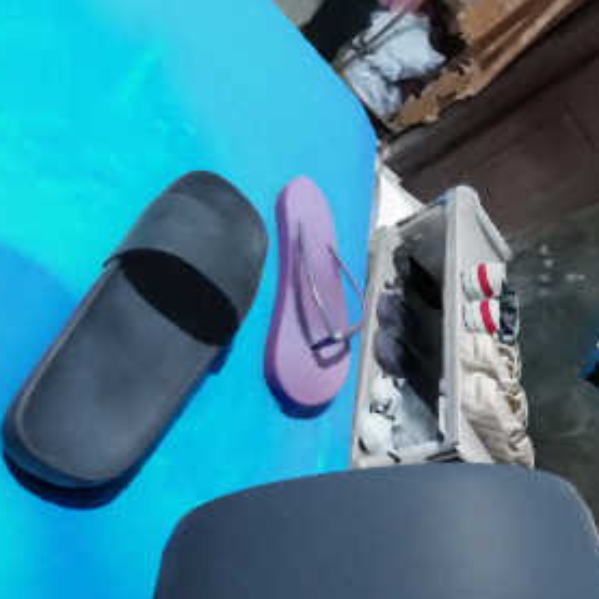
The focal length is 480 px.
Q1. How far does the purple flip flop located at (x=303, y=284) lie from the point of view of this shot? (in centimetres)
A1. 46.2 cm

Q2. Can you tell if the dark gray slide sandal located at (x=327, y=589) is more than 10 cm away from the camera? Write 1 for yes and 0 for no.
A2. 0

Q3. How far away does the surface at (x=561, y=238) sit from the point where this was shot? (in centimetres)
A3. 123.1 cm

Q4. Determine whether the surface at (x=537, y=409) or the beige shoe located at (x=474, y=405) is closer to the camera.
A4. The beige shoe located at (x=474, y=405)

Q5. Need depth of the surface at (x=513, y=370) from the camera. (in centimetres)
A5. 85.5 cm

